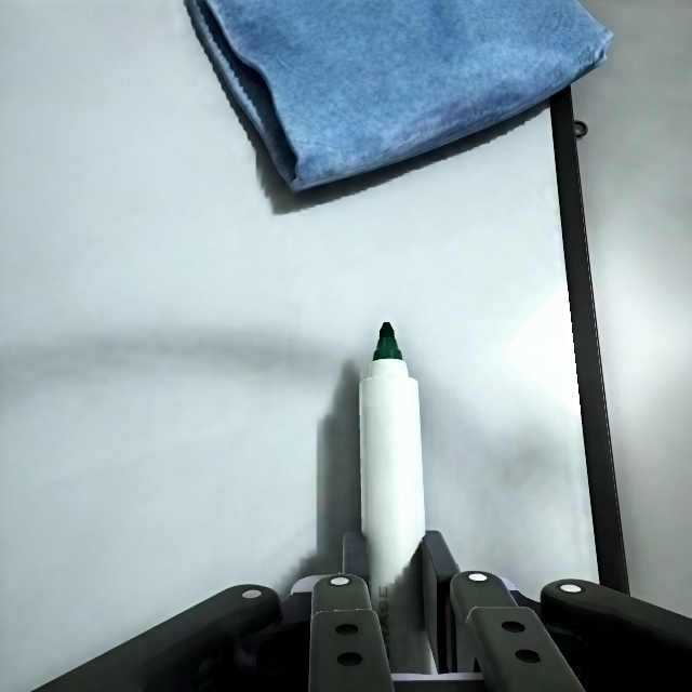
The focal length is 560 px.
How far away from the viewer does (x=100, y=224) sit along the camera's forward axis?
0.216 meters

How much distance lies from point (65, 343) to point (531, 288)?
17.4cm

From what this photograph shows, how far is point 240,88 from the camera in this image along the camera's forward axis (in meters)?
0.226

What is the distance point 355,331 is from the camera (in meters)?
0.206

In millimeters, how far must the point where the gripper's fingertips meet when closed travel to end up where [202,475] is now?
71

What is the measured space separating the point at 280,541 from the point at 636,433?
138mm

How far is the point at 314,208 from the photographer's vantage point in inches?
8.65

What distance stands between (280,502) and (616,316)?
0.150 m

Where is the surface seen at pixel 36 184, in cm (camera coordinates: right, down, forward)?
(-12.2, -6.4, 22.0)

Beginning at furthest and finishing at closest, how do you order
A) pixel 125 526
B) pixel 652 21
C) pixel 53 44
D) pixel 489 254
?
pixel 652 21
pixel 53 44
pixel 489 254
pixel 125 526

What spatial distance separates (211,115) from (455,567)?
0.195 metres

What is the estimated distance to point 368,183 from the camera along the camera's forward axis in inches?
8.79

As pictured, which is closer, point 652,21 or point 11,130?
point 11,130

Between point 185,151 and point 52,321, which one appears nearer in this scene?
point 52,321

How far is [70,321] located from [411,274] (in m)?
0.128

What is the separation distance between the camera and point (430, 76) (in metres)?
0.208

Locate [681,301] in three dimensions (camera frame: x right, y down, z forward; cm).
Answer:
(13.6, -1.8, 22.6)

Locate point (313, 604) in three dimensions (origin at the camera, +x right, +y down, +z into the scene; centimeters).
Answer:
(-0.7, 5.3, 11.3)

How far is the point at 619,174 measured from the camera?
24.1 centimetres

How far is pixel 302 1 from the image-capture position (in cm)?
22.3

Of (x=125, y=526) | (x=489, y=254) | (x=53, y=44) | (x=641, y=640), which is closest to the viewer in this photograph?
(x=641, y=640)

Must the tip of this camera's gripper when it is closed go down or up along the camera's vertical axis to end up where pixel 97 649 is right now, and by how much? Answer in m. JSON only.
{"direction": "down", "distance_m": 0.029}

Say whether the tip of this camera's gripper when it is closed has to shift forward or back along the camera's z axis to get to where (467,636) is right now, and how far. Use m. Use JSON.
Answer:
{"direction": "back", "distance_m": 0.065}

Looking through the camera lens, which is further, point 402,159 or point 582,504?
point 402,159

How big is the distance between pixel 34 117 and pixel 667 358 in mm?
273

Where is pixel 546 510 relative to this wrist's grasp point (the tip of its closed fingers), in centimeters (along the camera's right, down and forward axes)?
(5.4, -1.1, 2.3)

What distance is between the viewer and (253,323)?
0.676 feet
